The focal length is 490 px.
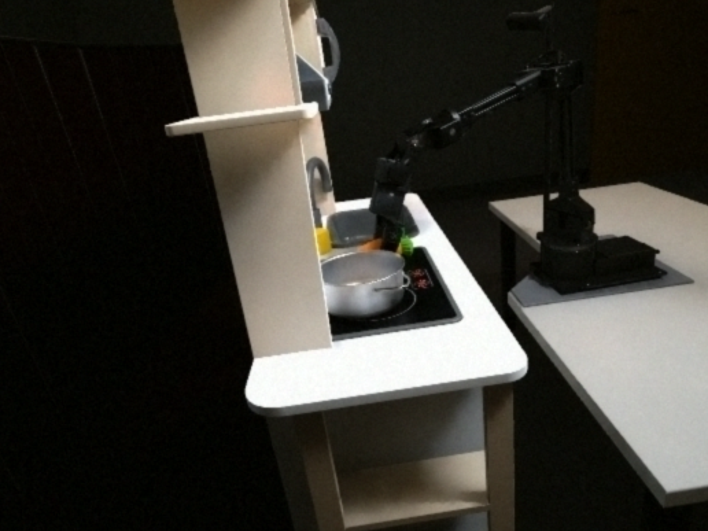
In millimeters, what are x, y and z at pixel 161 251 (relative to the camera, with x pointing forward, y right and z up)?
(2006, -771, 54)

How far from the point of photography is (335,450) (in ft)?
2.022

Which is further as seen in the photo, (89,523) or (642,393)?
(89,523)

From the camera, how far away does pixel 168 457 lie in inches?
49.30

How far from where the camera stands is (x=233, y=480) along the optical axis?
1140mm

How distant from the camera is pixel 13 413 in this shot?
1.209 m

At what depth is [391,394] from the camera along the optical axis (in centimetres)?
47.1

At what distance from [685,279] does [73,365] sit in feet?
4.956

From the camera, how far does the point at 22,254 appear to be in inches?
50.39

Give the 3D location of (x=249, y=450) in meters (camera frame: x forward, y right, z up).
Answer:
(1.229, -0.262, -0.467)

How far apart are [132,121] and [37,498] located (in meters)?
1.326

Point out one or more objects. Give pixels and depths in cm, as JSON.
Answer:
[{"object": "pot", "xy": [345, 279], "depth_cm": 69.5}]

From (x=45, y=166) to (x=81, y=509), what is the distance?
0.913 meters

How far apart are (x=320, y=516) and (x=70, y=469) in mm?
1020

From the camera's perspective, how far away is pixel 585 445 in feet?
3.535

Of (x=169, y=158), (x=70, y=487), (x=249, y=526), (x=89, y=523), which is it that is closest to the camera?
(x=249, y=526)

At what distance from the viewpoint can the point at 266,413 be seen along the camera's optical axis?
1.566 feet

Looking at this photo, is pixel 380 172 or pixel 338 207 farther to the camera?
pixel 338 207
